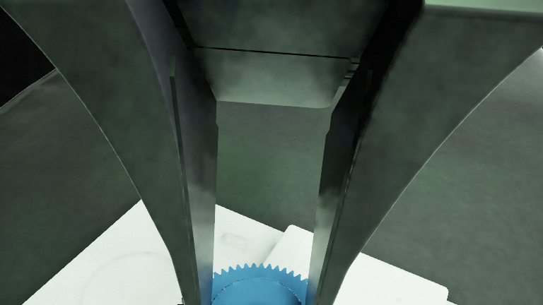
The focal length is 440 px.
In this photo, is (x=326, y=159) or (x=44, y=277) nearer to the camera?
(x=326, y=159)

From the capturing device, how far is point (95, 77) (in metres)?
0.080

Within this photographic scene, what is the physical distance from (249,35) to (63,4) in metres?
0.045

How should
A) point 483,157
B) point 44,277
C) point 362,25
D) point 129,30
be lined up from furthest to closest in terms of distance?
1. point 483,157
2. point 44,277
3. point 362,25
4. point 129,30

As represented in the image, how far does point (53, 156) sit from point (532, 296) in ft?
1.239

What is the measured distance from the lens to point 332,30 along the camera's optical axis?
0.093 m

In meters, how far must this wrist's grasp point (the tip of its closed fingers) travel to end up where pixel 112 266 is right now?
0.160

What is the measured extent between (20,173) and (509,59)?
37.5 cm

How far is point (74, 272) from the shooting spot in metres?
0.273

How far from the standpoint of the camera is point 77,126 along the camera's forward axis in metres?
0.411

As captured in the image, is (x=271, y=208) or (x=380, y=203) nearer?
(x=380, y=203)

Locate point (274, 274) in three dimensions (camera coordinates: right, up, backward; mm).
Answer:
(1, -48, -172)

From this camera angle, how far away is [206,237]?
5.24 inches

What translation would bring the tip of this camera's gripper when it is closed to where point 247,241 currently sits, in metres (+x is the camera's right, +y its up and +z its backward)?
(-0.013, 0.005, -0.149)

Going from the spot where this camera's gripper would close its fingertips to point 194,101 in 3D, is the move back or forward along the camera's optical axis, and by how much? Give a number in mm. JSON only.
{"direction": "back", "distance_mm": 42}

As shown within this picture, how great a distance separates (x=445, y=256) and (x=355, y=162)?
24.8cm

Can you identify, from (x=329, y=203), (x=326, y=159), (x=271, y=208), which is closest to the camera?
(x=329, y=203)

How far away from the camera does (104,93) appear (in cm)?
8.4

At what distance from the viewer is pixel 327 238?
11.2 cm

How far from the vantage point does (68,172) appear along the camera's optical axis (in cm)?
35.8

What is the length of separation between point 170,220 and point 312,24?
0.058 metres

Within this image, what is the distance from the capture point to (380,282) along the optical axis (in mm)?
262

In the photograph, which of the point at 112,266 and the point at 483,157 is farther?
the point at 483,157

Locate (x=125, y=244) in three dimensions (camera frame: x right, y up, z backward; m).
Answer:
(-0.098, -0.062, -0.293)

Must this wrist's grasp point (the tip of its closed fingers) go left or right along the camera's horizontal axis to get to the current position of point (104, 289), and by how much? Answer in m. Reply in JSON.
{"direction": "left", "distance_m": 0.097}

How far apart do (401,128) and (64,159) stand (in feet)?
1.143

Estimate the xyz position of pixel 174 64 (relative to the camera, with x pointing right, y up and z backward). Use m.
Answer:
(-0.020, 0.018, -0.088)
